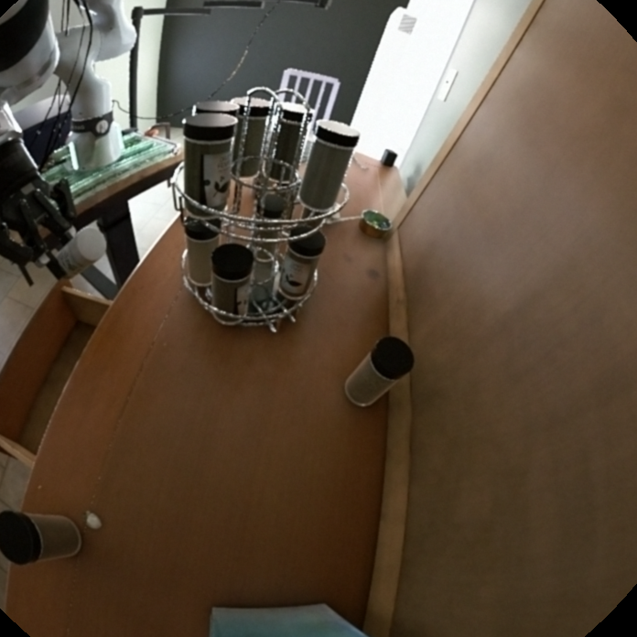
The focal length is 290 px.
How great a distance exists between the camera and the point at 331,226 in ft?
1.78

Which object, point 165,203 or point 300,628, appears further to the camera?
point 165,203

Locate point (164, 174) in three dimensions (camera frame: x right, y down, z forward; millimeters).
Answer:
(-482, -453, 756)

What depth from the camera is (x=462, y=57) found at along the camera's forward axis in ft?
1.80

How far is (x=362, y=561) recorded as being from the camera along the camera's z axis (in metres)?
0.23

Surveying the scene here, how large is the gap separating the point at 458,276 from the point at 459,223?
77mm

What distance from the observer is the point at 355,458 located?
297 mm

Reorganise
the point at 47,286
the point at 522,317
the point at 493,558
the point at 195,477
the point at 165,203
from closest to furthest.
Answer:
1. the point at 493,558
2. the point at 522,317
3. the point at 195,477
4. the point at 47,286
5. the point at 165,203

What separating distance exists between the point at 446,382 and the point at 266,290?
10.01 inches

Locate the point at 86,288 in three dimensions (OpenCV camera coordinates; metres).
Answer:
(-1.237, -0.154, 1.220)

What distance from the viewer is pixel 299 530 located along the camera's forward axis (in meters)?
0.24

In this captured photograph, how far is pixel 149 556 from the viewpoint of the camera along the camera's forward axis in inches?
6.97

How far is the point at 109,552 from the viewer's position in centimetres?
16.3

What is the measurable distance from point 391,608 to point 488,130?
0.55m

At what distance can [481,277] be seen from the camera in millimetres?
258

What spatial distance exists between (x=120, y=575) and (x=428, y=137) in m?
1.15

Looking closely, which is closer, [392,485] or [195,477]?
[195,477]

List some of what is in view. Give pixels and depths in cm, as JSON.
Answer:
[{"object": "white cylindrical container", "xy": [67, 266], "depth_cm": 23.7}, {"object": "spice jar", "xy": [324, 158], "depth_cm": 24.8}]
